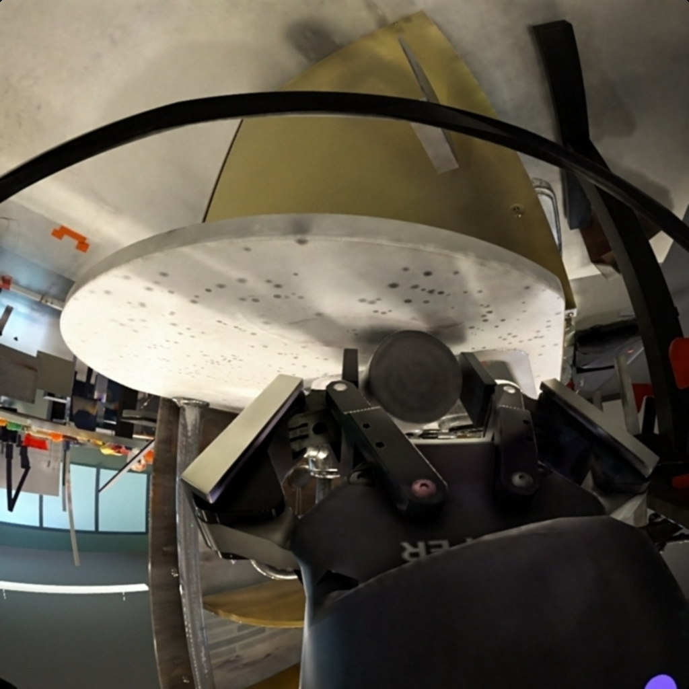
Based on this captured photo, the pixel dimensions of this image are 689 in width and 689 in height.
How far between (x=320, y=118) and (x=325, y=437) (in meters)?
0.384

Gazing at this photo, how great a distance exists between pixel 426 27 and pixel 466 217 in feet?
1.216

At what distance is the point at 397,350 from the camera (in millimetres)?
145

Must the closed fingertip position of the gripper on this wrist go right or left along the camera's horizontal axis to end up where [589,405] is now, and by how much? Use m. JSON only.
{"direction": "right", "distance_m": 0.057}

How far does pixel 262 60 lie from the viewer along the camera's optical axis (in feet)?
1.412

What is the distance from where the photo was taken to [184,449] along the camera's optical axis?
32.4 centimetres

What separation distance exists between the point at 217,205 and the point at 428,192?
33.0 cm

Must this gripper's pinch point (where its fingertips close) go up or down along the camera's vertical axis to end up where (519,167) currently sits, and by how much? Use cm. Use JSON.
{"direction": "up", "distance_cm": 12.6}

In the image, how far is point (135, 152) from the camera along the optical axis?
0.590 m

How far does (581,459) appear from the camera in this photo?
90 millimetres

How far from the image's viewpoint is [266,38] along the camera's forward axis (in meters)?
0.389

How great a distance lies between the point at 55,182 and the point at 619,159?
58.19 inches

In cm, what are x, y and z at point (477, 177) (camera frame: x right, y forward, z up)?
(9.0, 19.6, 11.3)

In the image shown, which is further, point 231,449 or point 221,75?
point 221,75

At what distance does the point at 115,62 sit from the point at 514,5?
712mm

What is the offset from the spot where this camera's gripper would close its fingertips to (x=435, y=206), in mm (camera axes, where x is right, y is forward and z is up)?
(30, 42, 103)

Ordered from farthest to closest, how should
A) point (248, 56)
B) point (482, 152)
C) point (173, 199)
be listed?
point (173, 199) → point (248, 56) → point (482, 152)

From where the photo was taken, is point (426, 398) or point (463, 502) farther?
point (426, 398)

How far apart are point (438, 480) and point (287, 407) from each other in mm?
53

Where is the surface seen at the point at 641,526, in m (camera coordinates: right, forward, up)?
(0.329, 0.226, -0.202)

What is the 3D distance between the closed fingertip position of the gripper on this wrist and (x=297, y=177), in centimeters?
25.5

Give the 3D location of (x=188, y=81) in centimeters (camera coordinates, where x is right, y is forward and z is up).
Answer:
(-29.7, 44.8, 50.0)

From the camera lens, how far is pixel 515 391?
0.384 ft

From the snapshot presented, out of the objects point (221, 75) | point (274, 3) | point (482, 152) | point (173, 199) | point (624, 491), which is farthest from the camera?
point (173, 199)

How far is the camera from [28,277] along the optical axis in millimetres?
1035

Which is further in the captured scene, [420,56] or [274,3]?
[274,3]

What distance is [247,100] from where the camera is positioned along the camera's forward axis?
0.098ft
